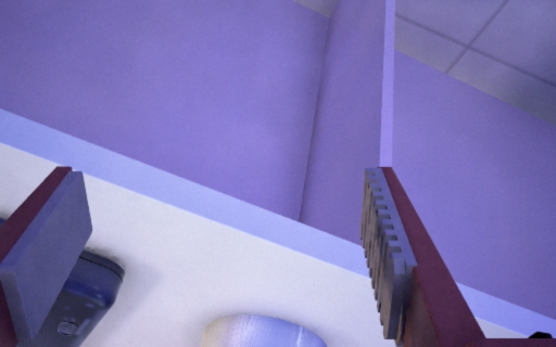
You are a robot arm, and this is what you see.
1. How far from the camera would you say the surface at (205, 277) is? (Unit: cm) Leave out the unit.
30.9
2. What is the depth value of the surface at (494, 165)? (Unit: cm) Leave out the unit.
130.8
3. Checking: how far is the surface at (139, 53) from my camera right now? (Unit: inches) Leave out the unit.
41.1
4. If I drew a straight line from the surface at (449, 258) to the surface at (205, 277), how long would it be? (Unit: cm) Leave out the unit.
85.8
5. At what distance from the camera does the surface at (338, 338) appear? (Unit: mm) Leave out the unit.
344
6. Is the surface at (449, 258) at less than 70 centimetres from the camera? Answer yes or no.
no
